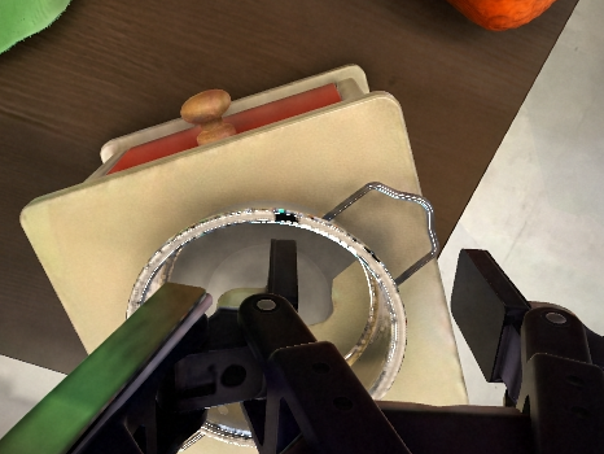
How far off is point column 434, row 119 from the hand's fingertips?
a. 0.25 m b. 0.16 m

b

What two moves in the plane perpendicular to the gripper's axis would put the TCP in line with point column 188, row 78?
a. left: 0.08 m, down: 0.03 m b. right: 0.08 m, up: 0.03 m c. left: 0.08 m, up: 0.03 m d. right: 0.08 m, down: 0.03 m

c

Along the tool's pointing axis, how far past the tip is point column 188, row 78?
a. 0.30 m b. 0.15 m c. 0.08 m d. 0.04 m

b

